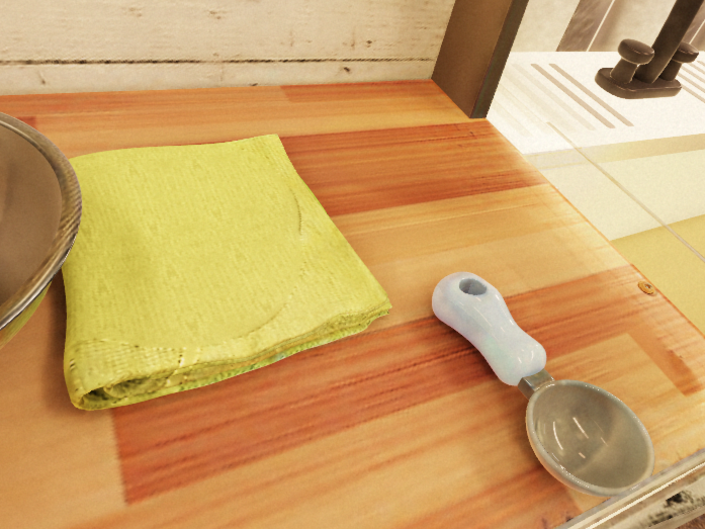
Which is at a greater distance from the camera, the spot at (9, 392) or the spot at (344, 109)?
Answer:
the spot at (344, 109)
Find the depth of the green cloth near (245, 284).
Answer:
17.3 cm
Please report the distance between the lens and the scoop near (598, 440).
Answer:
15.7 cm
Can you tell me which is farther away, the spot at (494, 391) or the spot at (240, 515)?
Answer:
the spot at (494, 391)
